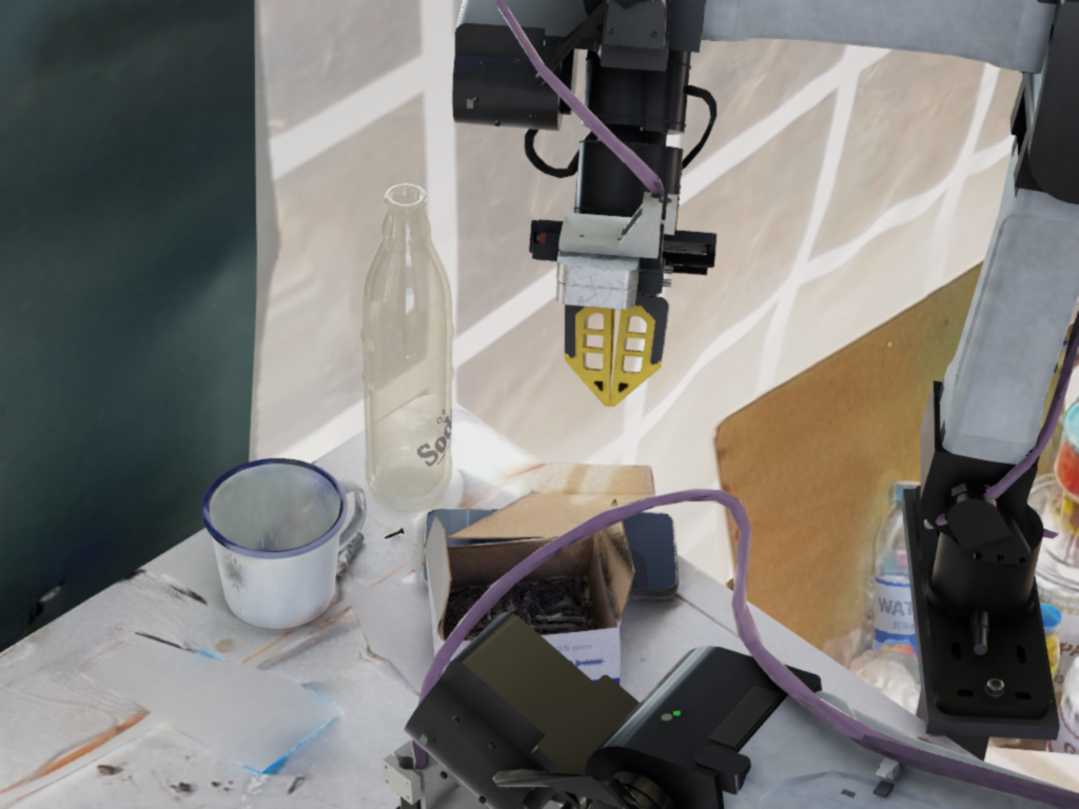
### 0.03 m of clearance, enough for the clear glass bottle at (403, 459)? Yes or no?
No.

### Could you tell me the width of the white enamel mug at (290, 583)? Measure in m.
0.09 m.

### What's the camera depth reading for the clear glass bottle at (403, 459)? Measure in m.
1.60 m.

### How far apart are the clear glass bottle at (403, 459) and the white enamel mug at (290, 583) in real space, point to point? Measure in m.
0.13 m.

